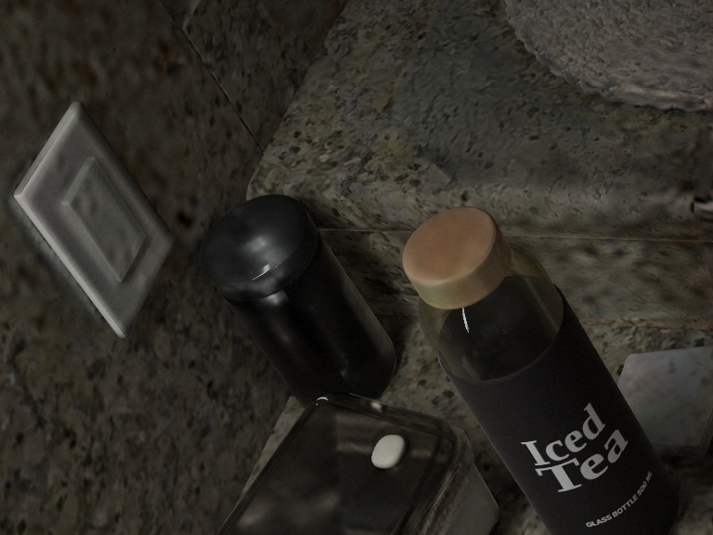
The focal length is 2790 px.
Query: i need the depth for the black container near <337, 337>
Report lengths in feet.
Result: 5.2
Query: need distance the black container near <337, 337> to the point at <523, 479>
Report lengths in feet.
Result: 0.7
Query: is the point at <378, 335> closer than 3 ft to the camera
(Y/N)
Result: N
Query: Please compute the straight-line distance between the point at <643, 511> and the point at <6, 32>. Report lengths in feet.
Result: 1.4
